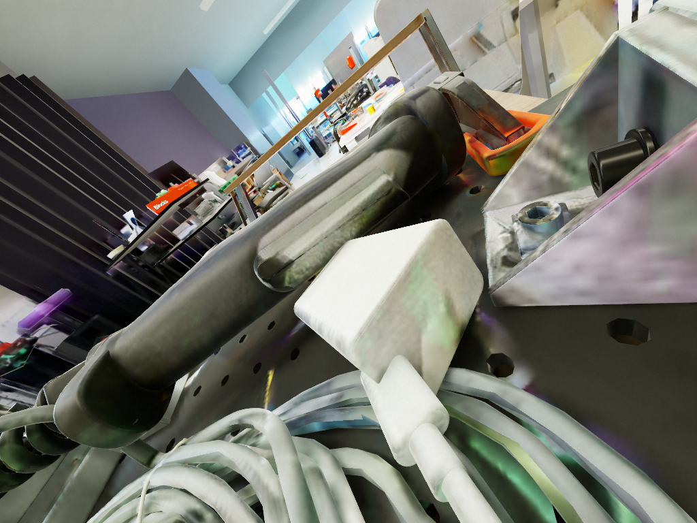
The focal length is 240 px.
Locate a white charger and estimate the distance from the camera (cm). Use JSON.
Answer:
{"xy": [433, 292], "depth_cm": 5.2}

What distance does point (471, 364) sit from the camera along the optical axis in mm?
62

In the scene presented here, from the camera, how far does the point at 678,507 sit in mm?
28

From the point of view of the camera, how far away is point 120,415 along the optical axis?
0.07 metres

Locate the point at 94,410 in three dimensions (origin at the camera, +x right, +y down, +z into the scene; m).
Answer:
(-0.073, 0.043, 0.068)

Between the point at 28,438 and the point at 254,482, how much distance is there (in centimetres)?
9.6

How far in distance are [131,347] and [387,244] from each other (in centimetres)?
9.6

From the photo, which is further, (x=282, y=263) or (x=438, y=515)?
(x=282, y=263)

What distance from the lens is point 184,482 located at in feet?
0.21

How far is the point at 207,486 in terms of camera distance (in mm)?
61

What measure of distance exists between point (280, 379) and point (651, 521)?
9.9 centimetres

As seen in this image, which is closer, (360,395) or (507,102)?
(360,395)

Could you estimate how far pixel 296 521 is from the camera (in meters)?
0.04

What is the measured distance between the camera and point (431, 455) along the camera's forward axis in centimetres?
3.1

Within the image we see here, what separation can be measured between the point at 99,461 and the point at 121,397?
0.10m

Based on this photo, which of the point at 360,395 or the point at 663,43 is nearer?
the point at 663,43

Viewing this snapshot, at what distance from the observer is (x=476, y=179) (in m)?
0.11

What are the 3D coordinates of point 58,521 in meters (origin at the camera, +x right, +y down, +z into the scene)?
(-0.129, 0.116, 0.105)
